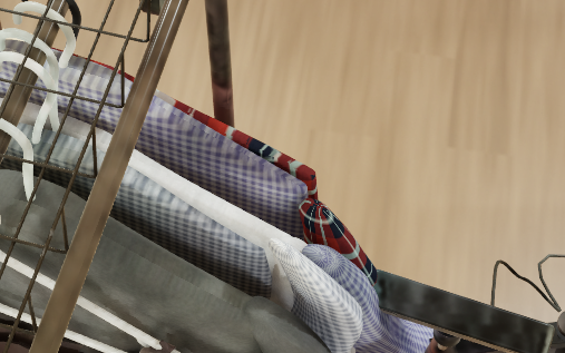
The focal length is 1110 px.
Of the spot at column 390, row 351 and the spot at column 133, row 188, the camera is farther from the spot at column 390, row 351.
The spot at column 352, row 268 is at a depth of 927 mm.
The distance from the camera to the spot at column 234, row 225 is 904 mm.
